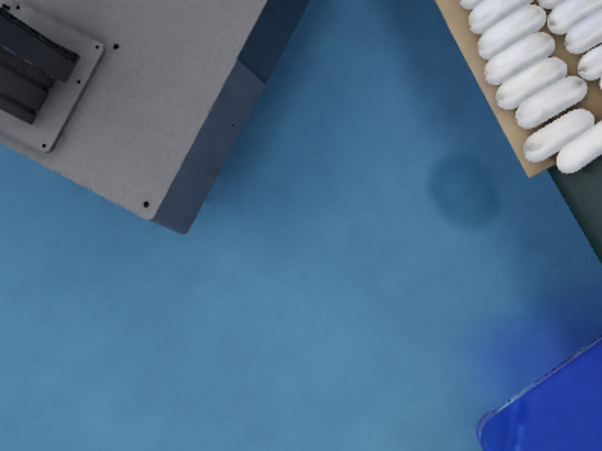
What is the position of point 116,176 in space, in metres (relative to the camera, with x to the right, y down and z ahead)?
(-0.283, -0.075, 2.485)

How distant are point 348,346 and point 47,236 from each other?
1.903 ft

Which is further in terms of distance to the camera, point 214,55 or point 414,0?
point 414,0

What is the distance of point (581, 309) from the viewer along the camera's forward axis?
2.695 metres

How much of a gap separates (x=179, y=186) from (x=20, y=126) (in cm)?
26.2

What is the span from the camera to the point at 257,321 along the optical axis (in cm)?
280.6

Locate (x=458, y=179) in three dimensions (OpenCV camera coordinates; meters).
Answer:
(0.272, -0.078, 2.765)

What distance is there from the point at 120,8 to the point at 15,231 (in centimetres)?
57.7

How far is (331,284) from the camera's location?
278.8 centimetres

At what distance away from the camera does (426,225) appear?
276.6 cm

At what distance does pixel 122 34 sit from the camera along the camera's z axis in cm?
251.2

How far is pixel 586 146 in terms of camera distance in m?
1.951

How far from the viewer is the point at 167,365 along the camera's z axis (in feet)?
9.282

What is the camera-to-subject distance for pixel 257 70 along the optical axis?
8.465ft

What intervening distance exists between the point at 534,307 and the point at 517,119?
0.778 meters

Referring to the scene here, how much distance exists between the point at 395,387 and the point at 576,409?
52.3cm

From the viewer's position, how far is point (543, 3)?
200.9 centimetres

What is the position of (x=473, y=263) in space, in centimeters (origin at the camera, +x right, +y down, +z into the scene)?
(29.5, 6.5, 274.2)

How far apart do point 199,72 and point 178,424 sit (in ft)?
2.196
